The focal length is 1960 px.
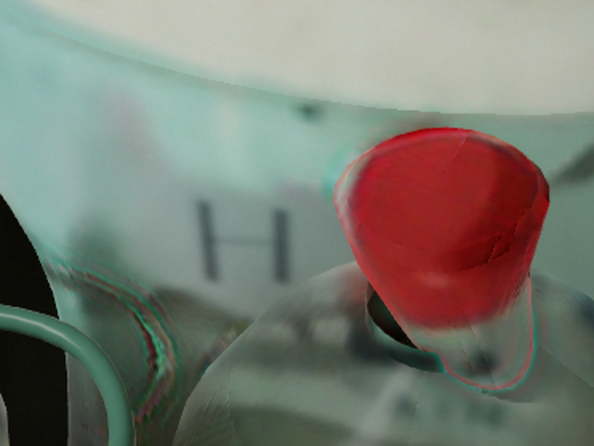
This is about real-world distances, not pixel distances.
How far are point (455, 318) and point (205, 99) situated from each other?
0.101 meters

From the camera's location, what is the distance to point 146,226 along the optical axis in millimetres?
406

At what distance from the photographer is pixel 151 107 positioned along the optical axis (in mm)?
370

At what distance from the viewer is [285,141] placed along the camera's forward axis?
36.2 centimetres

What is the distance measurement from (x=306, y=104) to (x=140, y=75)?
0.033 meters

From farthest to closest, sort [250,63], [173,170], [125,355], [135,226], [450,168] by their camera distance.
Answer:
[125,355] → [135,226] → [173,170] → [250,63] → [450,168]

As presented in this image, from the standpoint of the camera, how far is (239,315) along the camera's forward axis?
16.07 inches

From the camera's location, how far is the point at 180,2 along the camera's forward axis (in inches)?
13.37

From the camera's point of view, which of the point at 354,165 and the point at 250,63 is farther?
the point at 250,63

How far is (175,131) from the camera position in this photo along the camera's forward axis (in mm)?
373

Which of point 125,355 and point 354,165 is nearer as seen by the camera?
point 354,165

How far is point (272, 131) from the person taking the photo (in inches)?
14.22

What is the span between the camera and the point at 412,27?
33.0 centimetres

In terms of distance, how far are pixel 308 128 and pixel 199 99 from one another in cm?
2.1

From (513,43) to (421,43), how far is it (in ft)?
0.051

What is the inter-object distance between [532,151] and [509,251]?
0.268 ft

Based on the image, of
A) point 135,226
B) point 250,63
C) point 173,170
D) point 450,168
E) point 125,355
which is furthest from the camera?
point 125,355

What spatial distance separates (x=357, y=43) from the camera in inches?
13.16

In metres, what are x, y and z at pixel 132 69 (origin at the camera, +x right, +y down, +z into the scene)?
(-0.030, -0.028, 0.364)

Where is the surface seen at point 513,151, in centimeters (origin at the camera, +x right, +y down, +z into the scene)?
(3.2, -1.1, 28.8)

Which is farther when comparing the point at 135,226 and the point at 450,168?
the point at 135,226

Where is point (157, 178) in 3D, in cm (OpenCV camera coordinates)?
(-2.7, -0.9, 38.8)

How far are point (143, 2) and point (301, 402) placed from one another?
0.282ft
